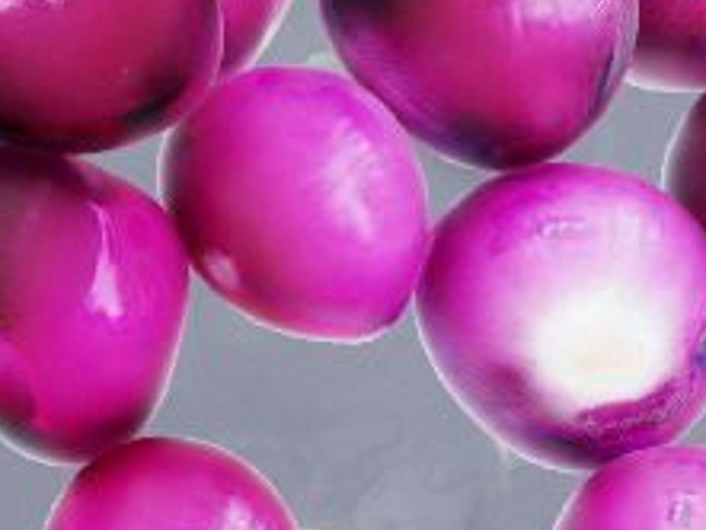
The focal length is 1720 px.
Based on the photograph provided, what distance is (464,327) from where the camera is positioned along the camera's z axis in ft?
1.59

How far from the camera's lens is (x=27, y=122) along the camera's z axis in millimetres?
439

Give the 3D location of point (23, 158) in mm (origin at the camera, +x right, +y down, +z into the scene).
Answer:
(-84, -28, 439)

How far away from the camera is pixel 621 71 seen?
19.55 inches

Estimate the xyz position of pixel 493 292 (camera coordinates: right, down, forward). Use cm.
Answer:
(3.8, 0.8, 48.0)

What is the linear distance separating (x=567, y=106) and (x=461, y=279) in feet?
0.18

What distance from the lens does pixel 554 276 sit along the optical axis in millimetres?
477

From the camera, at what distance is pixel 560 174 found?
0.50 metres

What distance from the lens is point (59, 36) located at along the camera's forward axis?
429mm

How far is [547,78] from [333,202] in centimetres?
6.7

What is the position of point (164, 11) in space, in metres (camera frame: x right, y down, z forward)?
(-0.047, -0.064, 0.434)

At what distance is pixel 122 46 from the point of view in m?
0.43

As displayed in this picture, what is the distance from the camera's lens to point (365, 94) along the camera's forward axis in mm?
490

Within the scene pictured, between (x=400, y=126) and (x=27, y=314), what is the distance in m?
0.13

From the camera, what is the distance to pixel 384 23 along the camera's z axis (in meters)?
0.48
